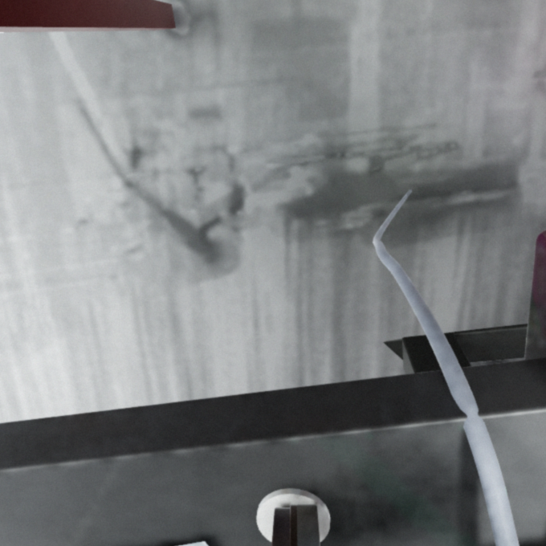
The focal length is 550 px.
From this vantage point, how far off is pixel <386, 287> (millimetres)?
915 millimetres
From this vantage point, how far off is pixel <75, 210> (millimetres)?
877 millimetres
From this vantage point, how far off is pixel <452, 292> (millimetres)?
915 millimetres
